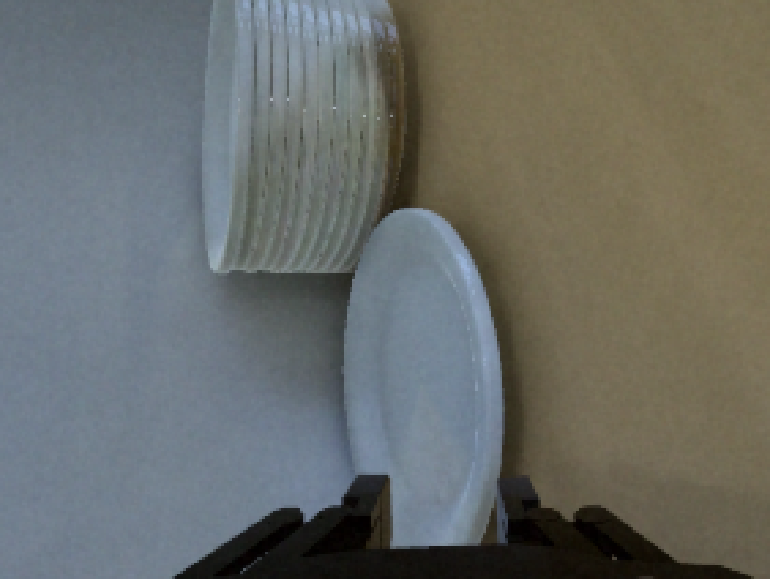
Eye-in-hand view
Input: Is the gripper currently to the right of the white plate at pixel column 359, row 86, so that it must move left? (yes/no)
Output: yes
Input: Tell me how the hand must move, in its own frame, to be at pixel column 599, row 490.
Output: 6 centimeters right; 2 centimeters down; 7 centimeters forward
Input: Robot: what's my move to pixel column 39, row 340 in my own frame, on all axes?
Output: 26 centimeters left; 3 centimeters up; 22 centimeters forward
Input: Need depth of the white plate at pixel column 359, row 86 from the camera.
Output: 33 centimeters
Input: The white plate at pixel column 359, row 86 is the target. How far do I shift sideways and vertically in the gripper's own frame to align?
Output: 5 centimeters left; 17 centimeters up
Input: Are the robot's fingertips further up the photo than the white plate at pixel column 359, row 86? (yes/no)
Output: no
